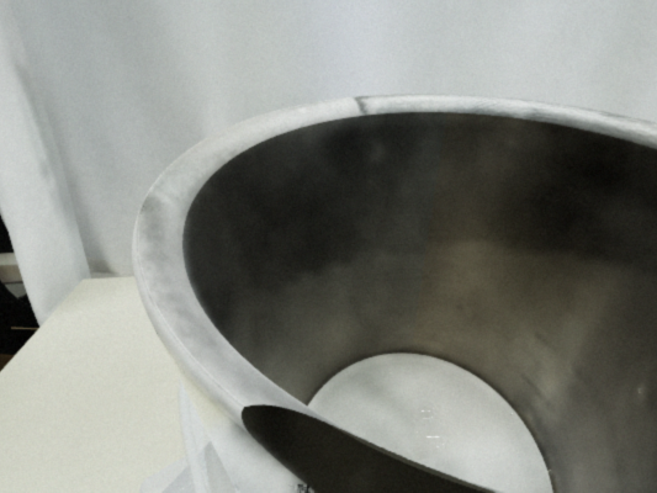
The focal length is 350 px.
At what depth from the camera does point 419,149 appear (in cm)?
7.0

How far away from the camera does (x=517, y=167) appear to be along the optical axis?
65mm

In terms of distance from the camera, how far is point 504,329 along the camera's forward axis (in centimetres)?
8.3

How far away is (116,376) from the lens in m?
0.290

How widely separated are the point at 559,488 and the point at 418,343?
1.72 inches

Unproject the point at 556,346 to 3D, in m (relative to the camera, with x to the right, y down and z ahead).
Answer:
(0.049, 0.022, 0.072)

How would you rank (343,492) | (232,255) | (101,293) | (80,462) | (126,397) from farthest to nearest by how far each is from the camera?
(101,293)
(126,397)
(80,462)
(232,255)
(343,492)

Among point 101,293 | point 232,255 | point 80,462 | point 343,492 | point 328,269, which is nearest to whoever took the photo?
point 343,492

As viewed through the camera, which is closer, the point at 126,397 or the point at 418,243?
the point at 418,243

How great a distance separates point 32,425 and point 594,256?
344mm

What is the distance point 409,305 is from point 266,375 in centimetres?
4.3

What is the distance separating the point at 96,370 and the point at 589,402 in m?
0.337

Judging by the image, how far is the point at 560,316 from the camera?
0.229 feet

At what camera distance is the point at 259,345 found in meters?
0.065

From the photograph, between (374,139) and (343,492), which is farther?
(374,139)

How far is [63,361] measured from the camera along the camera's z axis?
306mm

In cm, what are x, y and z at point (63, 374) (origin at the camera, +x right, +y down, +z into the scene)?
(-20.8, 10.1, 29.6)

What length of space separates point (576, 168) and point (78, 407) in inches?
13.16

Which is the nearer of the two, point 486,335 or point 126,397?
point 486,335

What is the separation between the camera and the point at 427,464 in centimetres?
7.9

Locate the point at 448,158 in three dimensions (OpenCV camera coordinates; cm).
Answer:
(2.5, -1.8, 7.0)

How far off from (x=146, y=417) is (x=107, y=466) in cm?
3.3

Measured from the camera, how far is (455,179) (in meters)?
0.072
